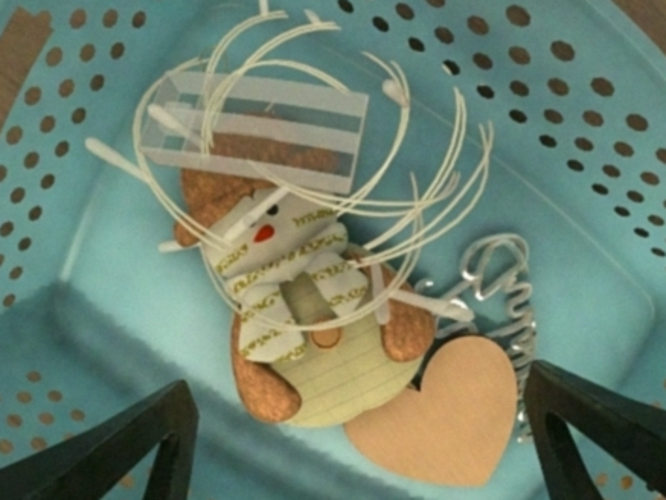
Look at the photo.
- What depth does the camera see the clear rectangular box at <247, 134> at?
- Somewhere near 4.5 in.
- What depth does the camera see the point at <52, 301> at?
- Somewhere near 5.9 in.
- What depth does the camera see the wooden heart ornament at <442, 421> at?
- Somewhere near 5.6 in.
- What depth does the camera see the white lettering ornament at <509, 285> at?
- Somewhere near 5.5 in.
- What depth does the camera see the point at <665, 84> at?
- Somewhere near 2.3 in.
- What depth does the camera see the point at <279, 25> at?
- Somewhere near 5.4 in.
